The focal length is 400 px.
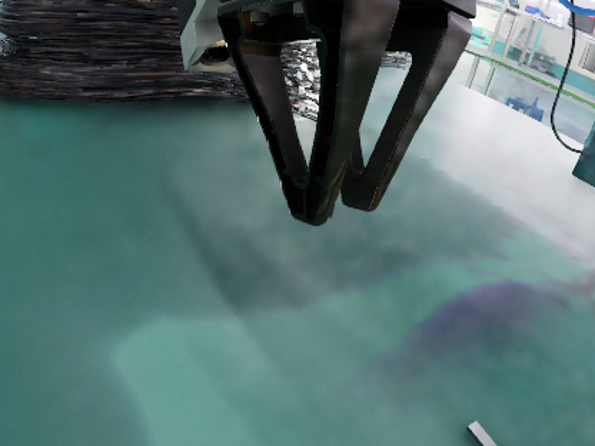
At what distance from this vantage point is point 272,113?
12.6 cm

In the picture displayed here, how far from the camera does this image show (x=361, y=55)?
9.2 centimetres

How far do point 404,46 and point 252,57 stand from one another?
0.050 metres

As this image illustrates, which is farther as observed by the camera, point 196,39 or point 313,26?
point 196,39

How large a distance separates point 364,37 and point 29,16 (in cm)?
37.6

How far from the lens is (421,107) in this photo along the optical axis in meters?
0.123

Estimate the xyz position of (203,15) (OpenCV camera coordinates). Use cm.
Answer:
(-4.4, -9.1, 15.9)

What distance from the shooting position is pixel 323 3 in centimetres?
9.2

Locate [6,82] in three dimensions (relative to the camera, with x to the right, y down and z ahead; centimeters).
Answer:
(-32.9, -13.9, 34.5)

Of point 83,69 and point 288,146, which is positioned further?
point 83,69

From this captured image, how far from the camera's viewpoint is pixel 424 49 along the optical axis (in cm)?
11.4

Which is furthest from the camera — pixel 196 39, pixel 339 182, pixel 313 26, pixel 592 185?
pixel 592 185

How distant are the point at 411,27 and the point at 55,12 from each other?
1.210 ft

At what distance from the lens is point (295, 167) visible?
5.07 inches

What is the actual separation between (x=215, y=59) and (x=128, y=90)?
0.255 metres

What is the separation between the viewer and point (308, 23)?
0.092 metres

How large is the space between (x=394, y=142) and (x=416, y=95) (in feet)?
0.059

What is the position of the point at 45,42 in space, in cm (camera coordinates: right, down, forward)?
(-27.6, -17.8, 33.8)

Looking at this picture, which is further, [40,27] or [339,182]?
[40,27]

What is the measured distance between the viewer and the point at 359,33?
8.7 cm

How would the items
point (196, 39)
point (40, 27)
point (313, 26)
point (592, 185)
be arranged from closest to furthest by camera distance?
point (313, 26)
point (196, 39)
point (40, 27)
point (592, 185)

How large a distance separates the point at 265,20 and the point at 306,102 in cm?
38.6

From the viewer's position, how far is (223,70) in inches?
7.73
